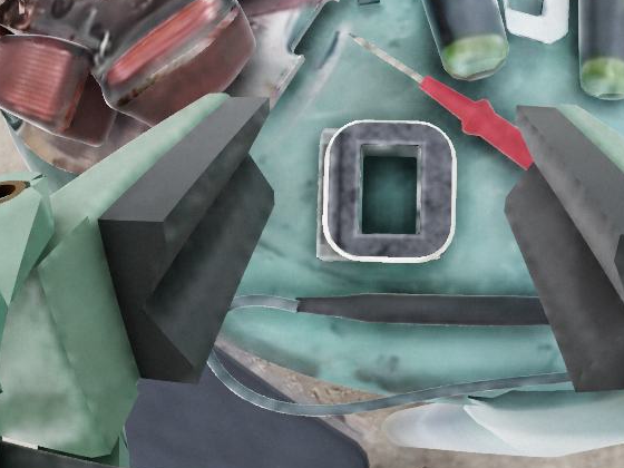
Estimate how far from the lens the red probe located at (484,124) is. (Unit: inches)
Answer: about 5.0 inches
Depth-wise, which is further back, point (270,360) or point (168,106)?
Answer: point (270,360)
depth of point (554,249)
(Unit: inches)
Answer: about 2.8 inches
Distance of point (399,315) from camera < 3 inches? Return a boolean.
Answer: false
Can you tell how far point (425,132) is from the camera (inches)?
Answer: about 4.7 inches
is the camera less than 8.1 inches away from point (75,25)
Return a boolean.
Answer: true
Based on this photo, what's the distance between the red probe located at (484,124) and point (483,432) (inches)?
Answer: about 8.6 inches
